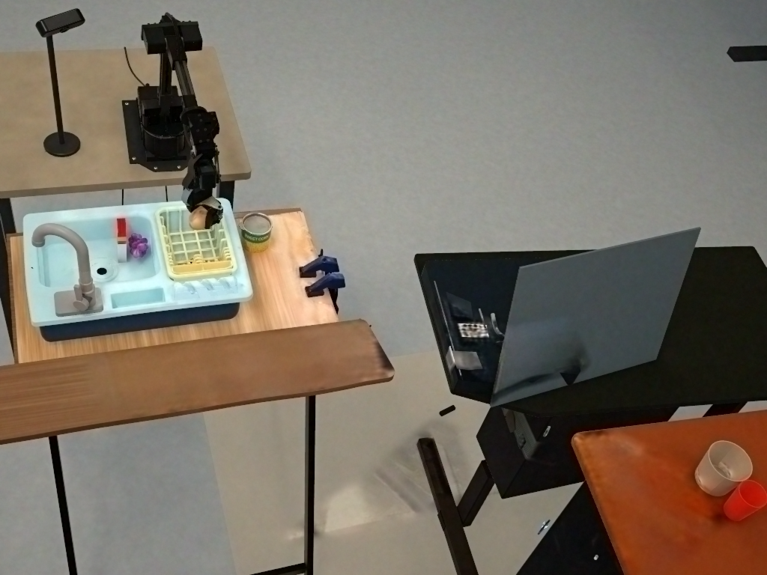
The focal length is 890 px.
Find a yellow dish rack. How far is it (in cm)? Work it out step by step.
Pixel: (221, 266)
Opposite edges: (161, 248), (229, 234)
Size in the image = sqrt((229 - 161)^2 + (248 - 234)^2) = 69 px
Actual size ≈ 13.1 cm
Distance = focal length * actual size / size in the image = 890 * 13.1 / 69 = 169.0 cm
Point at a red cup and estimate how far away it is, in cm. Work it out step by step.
Pixel: (753, 498)
Opposite edges: (723, 511), (763, 488)
Size in the image = sqrt((763 - 723)^2 + (511 - 488)^2) = 46 px
Actual size ≈ 8.6 cm
Distance = focal length * actual size / size in the image = 890 * 8.6 / 46 = 166.4 cm
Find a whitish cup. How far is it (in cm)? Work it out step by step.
Pixel: (721, 454)
Opposite edges: (702, 489), (742, 449)
Size in the image = sqrt((742 - 702)^2 + (489 - 449)^2) = 57 px
Actual size ≈ 10.6 cm
Distance = focal length * actual size / size in the image = 890 * 10.6 / 57 = 165.5 cm
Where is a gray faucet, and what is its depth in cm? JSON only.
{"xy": [82, 295], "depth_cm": 150.4}
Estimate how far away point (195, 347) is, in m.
1.53
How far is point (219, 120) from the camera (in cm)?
209.0
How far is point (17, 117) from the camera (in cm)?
197.7
